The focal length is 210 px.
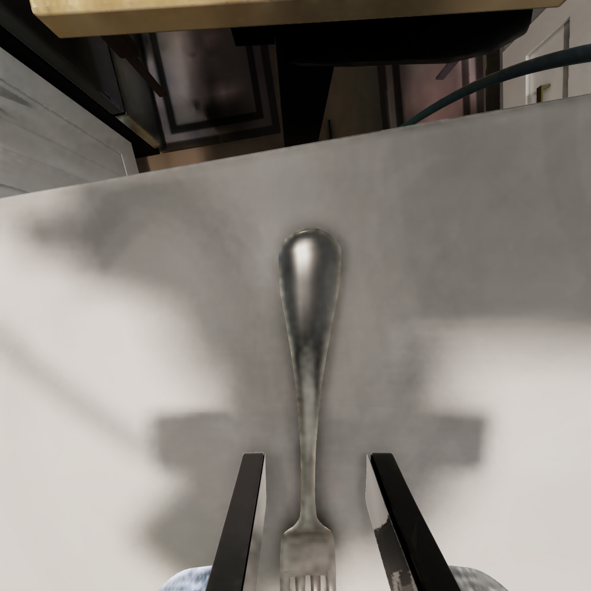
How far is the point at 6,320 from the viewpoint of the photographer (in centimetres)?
8.4

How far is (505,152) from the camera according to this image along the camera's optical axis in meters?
0.074

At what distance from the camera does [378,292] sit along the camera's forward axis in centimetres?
8.2

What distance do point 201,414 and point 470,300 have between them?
0.395 feet

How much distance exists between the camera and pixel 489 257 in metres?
0.080

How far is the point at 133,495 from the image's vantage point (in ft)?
0.317

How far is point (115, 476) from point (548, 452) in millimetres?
195

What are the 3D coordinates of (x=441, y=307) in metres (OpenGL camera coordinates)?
(0.058, -0.005, -0.083)

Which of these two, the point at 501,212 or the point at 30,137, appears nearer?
the point at 501,212

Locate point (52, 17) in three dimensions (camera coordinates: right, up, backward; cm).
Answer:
(-26.6, 30.6, -23.0)

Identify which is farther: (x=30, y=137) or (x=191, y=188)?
(x=30, y=137)

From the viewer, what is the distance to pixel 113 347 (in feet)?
0.281

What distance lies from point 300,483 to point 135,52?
25.21 inches

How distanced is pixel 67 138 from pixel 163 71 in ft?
1.955

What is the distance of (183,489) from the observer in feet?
0.316

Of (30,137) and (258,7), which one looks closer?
(258,7)

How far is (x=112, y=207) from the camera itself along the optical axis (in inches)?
3.04
